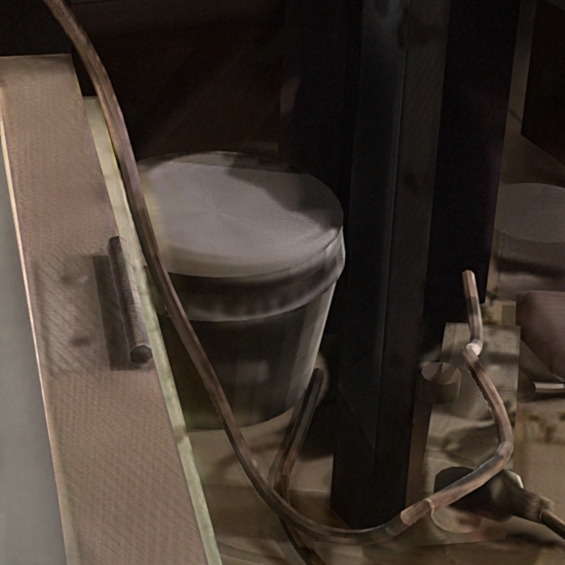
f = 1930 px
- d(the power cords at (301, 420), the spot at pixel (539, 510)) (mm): 195
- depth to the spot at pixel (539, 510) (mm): 1023
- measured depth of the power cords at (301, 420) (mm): 1168
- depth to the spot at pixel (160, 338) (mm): 804
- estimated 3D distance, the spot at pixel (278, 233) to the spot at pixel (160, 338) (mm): 349
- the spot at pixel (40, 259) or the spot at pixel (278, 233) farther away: spot at pixel (278, 233)
